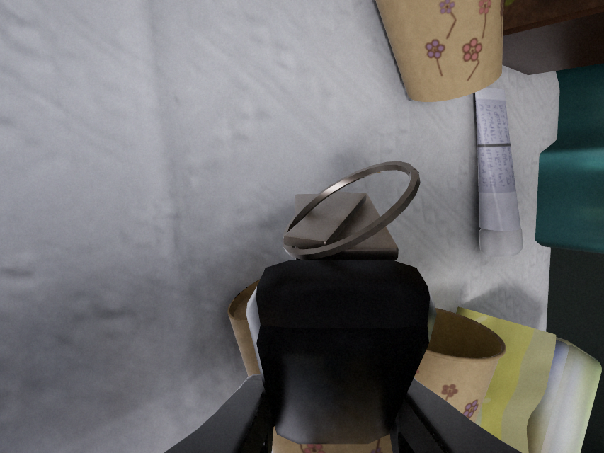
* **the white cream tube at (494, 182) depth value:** 29.7 cm.
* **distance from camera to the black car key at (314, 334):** 6.2 cm.
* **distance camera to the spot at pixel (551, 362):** 26.1 cm.
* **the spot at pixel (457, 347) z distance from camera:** 26.7 cm.
